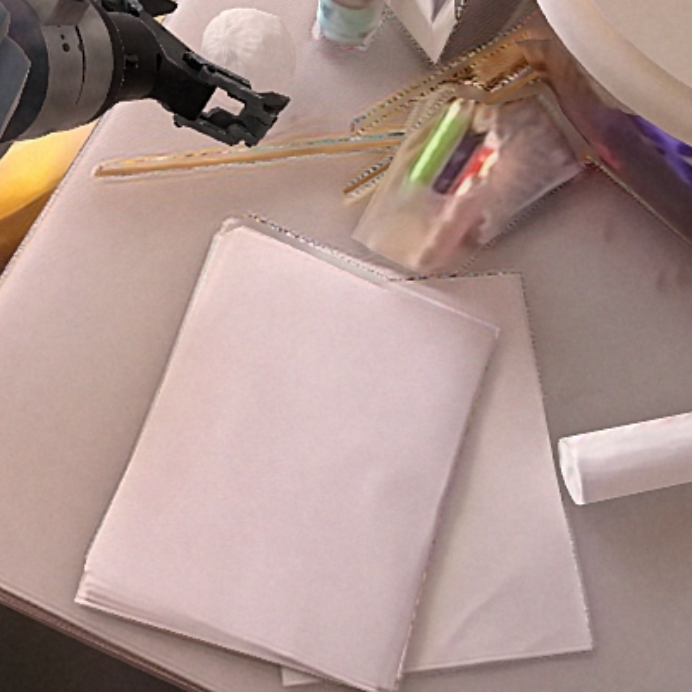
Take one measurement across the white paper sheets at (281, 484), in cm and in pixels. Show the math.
True span: about 24.5 cm
Endpoints: (232, 648), (347, 272)
Apparent span = sqrt((347 - 232)^2 + (648 - 272)^2) = 393 px
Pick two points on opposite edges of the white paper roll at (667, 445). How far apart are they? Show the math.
True span: about 4.2 cm
Endpoints: (662, 418), (675, 485)
Apparent span = sqrt((675 - 662)^2 + (485 - 418)^2) = 68 px
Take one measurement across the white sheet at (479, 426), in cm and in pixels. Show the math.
True span: about 24.3 cm
Endpoints: (470, 277), (494, 662)
Apparent span = sqrt((494 - 470)^2 + (662 - 277)^2) = 386 px
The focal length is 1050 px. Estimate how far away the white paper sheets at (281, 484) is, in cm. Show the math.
Distance = focal length * true span / apparent span = 1050 * 24.5 / 393 = 65.5 cm
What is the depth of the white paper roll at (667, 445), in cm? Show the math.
Distance = focal length * true span / apparent span = 1050 * 4.2 / 68 = 64.9 cm
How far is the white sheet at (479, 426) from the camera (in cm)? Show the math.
Distance = focal length * true span / apparent span = 1050 * 24.3 / 386 = 66.1 cm
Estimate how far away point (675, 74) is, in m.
0.71
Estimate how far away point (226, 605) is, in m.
0.61
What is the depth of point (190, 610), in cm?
60.8
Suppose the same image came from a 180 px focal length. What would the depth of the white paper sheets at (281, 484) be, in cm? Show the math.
Distance = focal length * true span / apparent span = 180 * 24.5 / 393 = 11.2 cm
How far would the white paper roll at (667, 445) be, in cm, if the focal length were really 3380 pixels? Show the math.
Distance = focal length * true span / apparent span = 3380 * 4.2 / 68 = 208.8 cm
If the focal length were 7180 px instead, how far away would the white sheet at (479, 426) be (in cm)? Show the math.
Distance = focal length * true span / apparent span = 7180 * 24.3 / 386 = 452.0 cm
